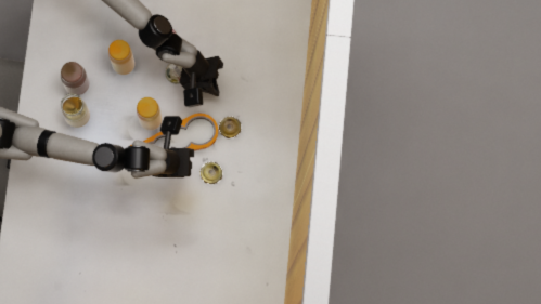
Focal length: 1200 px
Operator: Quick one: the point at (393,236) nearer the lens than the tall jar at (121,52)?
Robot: nope
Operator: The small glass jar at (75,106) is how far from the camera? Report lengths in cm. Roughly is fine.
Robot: about 294 centimeters
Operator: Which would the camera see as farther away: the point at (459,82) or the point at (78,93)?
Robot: the point at (459,82)
